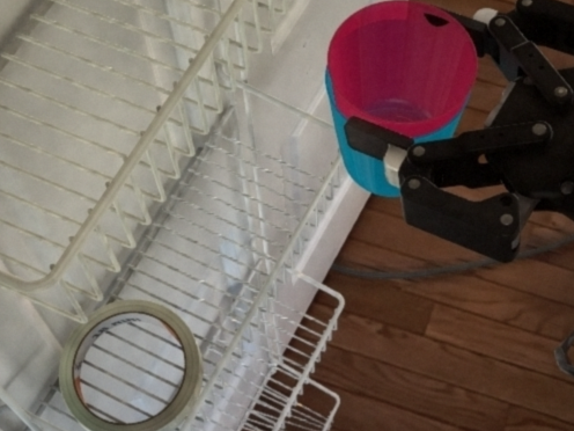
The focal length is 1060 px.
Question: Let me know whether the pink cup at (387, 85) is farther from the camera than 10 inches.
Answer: Yes

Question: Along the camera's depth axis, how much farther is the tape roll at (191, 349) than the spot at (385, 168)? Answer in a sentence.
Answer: The offset in depth of the tape roll at (191, 349) relative to the spot at (385, 168) is 9.3 inches.

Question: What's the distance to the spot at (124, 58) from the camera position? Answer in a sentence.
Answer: In this image, the depth of the spot at (124, 58) is roughly 26.5 inches.

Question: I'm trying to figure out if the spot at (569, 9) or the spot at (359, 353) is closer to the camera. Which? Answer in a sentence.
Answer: Between the spot at (569, 9) and the spot at (359, 353), the one closer to the camera is the spot at (569, 9).

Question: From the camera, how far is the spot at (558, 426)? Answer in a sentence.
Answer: The spot at (558, 426) sits 59.5 inches from the camera.

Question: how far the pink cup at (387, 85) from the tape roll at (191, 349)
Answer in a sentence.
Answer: The direct distance between the pink cup at (387, 85) and the tape roll at (191, 349) works out to 10.0 inches.

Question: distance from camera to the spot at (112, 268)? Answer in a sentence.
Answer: The camera sees the spot at (112, 268) at a depth of 18.7 inches.

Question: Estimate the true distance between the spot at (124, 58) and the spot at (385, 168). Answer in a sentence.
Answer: The Euclidean distance from the spot at (124, 58) to the spot at (385, 168) measures 9.0 inches.

